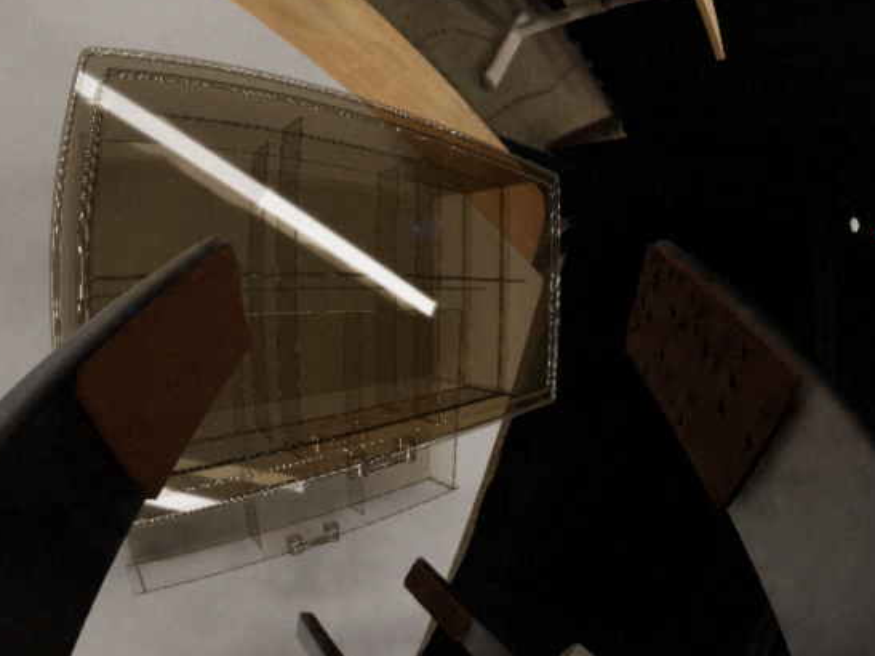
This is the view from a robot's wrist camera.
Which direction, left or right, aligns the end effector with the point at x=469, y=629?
right

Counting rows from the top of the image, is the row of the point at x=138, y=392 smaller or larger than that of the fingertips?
larger

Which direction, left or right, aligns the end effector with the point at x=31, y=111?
left

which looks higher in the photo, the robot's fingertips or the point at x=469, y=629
the robot's fingertips

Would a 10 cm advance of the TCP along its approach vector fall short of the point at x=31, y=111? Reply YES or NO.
NO

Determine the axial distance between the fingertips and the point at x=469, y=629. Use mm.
8 mm

